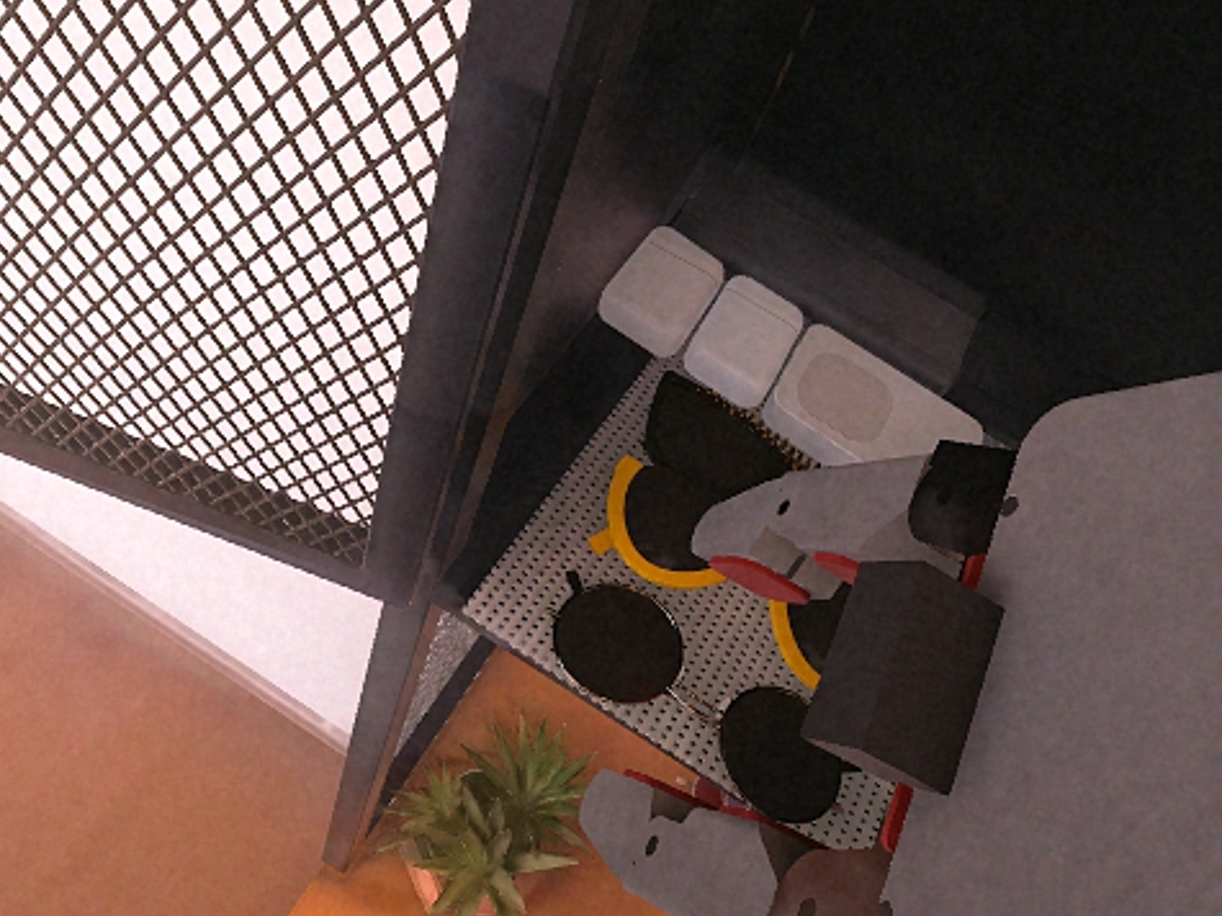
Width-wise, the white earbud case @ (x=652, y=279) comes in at 4.4 cm.
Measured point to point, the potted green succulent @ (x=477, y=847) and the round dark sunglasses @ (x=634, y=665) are 35.7 cm apart.
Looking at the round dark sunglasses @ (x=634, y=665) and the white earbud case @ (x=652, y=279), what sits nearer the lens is the round dark sunglasses.
